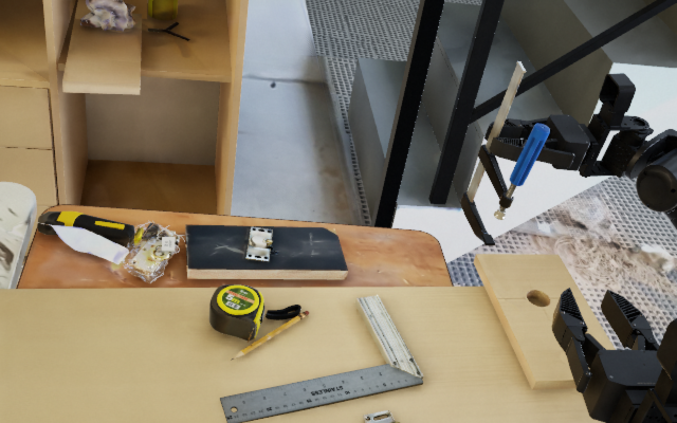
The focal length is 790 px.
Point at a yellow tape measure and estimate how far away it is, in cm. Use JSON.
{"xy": [230, 306], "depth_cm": 101.1}
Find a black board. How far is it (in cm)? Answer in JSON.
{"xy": [209, 241], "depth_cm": 117.2}
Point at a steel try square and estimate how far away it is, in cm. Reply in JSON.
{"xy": [325, 394], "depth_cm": 96.8}
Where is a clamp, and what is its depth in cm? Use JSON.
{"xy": [496, 177], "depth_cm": 120.2}
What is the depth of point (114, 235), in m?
1.15
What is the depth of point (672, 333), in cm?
66.1
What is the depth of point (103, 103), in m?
2.28
